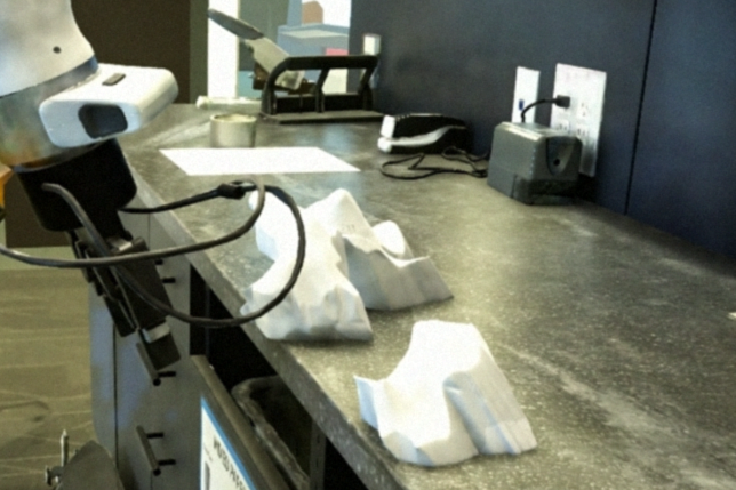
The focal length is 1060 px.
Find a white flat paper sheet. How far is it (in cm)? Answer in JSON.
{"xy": [295, 158], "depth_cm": 181.1}
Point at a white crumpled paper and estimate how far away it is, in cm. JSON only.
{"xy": [414, 415], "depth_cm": 73.2}
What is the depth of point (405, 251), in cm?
112.7
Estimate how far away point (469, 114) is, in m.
1.935
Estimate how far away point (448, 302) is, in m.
1.080
